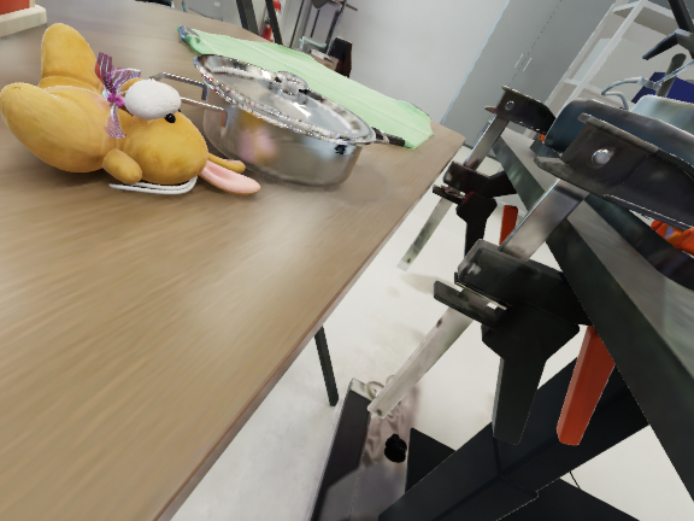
Along the camera's viewing axis, the orange toy seen at (119, 144) is 4.8 in out.
As for the spot at pixel (557, 486) and the pot lid seen at (311, 113), the farther away is the spot at pixel (557, 486).
The Euclidean distance from the orange toy seen at (119, 144) to the pot lid seen at (311, 113) measures 3.6 in.
Comparing the spot at pixel (419, 452) with the spot at pixel (513, 487), the nearer to the camera is the spot at pixel (513, 487).
Measured from the camera, the spot at pixel (71, 173) is 4.6 in away.
The actual distance between the spot at pixel (76, 373) and the spot at pixel (237, 376) is close to 1.3 in.
The picture puts the spot at pixel (439, 164) at a depth of 13.5 in.
Relative to the camera, the spot at pixel (76, 373) sits at a depth of 2.7 in.
